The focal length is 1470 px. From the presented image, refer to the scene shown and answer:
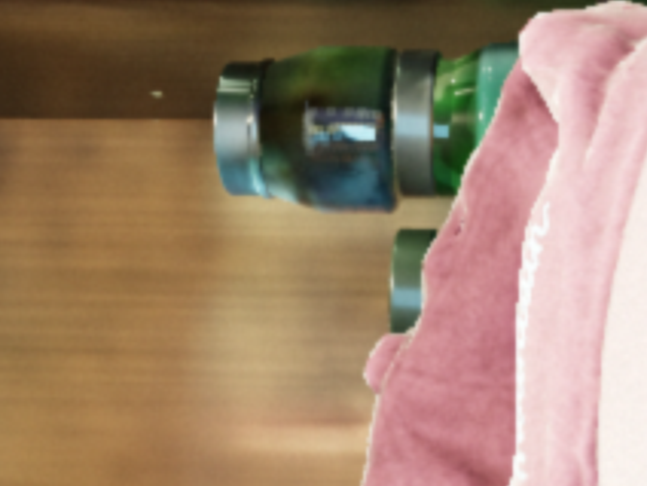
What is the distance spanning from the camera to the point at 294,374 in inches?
25.49

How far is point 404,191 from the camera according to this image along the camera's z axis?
51.8 centimetres

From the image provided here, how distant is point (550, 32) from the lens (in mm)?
320

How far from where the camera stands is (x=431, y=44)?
22.01 inches

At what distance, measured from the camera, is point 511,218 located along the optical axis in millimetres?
344

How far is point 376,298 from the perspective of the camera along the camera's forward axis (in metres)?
0.648

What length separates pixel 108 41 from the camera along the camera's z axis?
58.2 centimetres

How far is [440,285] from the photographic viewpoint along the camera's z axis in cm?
36.2

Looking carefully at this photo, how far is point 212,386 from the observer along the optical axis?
2.142 ft

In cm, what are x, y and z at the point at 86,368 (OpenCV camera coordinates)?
(-10.3, 5.5, 66.5)
